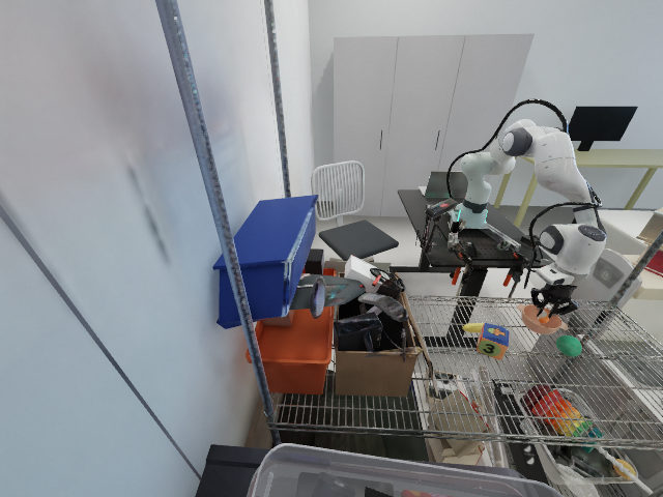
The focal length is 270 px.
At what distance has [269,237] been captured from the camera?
0.650 metres

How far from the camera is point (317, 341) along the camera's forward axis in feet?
2.551

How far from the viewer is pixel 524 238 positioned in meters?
1.456

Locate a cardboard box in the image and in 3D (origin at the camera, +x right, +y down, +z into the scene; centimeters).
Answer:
(356, 367), at (6.9, 32.2, 73.9)

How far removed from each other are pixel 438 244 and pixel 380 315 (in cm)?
74.3

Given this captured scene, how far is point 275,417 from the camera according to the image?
76.7cm

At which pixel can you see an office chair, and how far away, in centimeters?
(356, 239), 206.2 centimeters

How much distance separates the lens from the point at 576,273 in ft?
2.752

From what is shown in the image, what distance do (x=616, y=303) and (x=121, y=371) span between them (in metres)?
1.624

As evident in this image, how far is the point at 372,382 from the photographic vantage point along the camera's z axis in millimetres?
776

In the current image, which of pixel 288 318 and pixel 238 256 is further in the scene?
pixel 288 318

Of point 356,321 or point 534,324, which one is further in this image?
point 534,324

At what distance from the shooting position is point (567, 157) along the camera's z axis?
894mm

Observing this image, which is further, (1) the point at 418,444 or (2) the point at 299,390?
(1) the point at 418,444

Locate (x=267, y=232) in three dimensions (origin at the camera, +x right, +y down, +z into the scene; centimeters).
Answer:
(-15.7, -4.0, 67.1)

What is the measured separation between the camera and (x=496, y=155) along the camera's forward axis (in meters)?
1.225

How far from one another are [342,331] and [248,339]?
0.239 meters

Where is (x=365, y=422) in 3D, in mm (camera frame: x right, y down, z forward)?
(131, 677, 1056)

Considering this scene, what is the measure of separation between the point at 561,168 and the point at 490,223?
801 millimetres
